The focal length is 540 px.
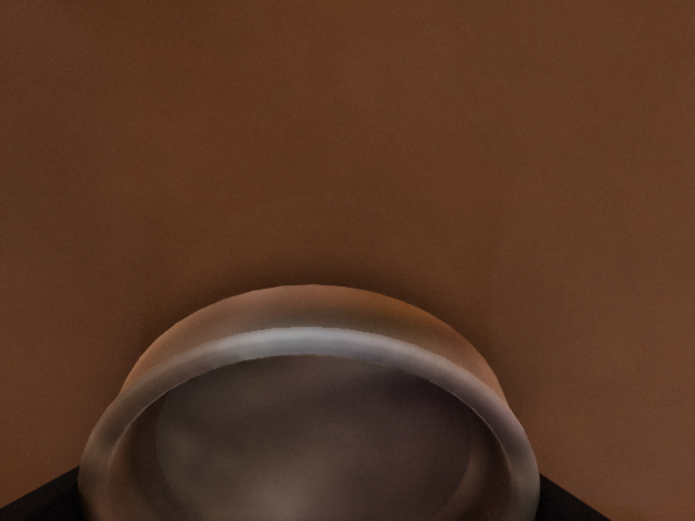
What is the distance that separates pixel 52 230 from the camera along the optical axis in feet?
0.329

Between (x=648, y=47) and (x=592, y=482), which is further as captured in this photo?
(x=592, y=482)

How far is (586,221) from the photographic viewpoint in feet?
0.335

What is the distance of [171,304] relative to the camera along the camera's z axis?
10.8cm

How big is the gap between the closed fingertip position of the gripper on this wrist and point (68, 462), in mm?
61

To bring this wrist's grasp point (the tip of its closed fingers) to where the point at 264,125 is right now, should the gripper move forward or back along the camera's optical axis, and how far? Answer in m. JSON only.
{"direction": "back", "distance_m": 0.019}

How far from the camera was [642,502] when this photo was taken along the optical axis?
138 mm

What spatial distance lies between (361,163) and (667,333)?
2.97 inches

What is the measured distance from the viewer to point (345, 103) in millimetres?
91

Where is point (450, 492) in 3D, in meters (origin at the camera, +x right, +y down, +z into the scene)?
(0.022, 0.050, 0.115)

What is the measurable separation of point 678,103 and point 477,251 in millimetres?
42

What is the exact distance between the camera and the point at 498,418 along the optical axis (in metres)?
0.086

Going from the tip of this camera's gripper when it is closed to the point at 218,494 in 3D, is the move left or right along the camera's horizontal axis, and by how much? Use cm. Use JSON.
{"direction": "left", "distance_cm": 2.0}

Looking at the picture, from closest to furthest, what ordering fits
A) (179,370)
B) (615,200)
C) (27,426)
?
1. (179,370)
2. (615,200)
3. (27,426)

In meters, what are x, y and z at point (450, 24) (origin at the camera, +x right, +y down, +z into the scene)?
(0.016, -0.038, 0.086)

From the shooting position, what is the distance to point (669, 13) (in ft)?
0.282

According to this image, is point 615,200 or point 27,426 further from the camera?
point 27,426

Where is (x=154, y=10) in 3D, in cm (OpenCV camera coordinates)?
(-3.0, -3.9, 8.4)

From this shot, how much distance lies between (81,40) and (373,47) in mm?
46

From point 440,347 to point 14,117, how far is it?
8.1 cm

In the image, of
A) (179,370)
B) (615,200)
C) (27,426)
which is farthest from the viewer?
(27,426)

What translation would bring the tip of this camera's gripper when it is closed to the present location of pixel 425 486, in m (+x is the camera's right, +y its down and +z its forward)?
(0.023, 0.002, 0.003)

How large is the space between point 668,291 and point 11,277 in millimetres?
130

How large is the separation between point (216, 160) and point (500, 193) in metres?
0.051

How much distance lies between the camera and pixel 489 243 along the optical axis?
10.4cm

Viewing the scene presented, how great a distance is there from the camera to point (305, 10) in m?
0.084
